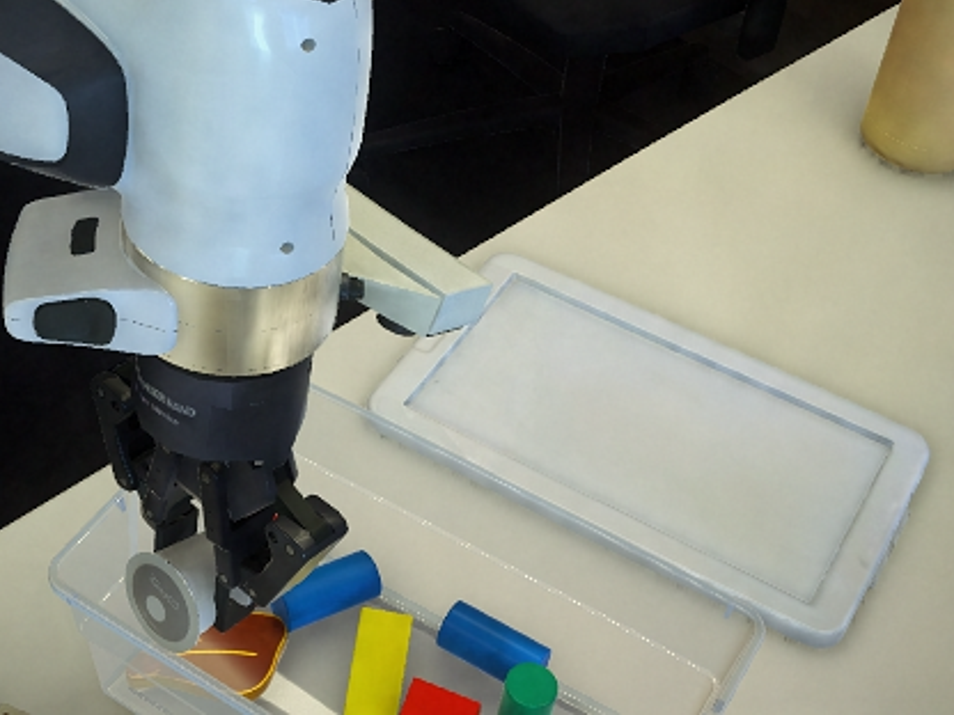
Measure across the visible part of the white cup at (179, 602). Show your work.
True span ≈ 4.5 cm
Endpoints: (162, 549), (194, 644)
Apparent span = sqrt((194 - 162)^2 + (644 - 549)^2) = 100 px
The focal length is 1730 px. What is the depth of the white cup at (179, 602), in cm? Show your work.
Depth = focal length * true span / apparent span = 1730 * 4.5 / 100 = 77.8 cm
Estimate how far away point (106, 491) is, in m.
1.082
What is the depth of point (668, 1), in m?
2.041
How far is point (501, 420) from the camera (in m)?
1.145
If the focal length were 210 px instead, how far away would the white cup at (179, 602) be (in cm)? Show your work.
Depth = focal length * true span / apparent span = 210 * 4.5 / 100 = 9.4 cm
